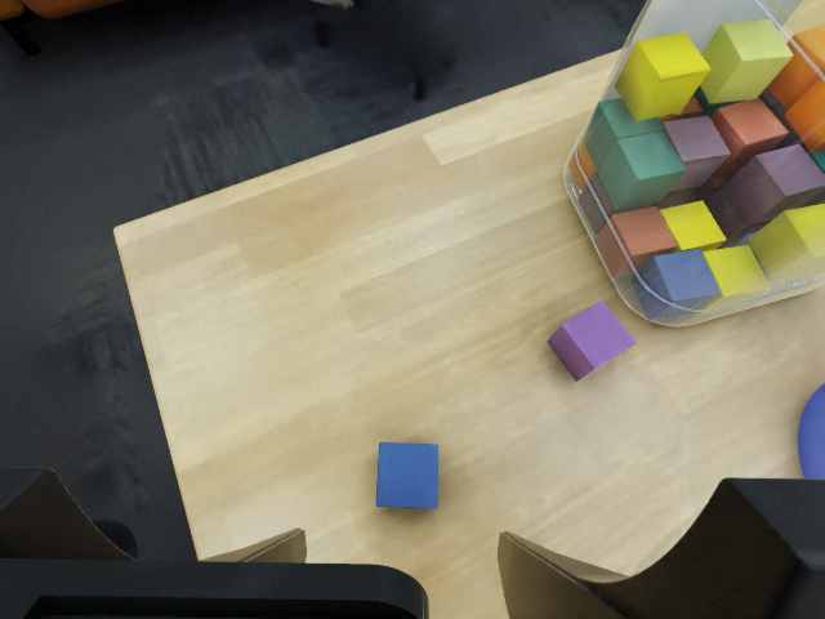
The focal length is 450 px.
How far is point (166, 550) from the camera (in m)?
0.851
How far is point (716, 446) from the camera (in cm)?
21.9
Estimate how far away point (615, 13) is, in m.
1.453
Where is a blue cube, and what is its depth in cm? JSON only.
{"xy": [411, 473], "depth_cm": 18.8}
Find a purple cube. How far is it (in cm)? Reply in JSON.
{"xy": [588, 335], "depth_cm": 21.3}
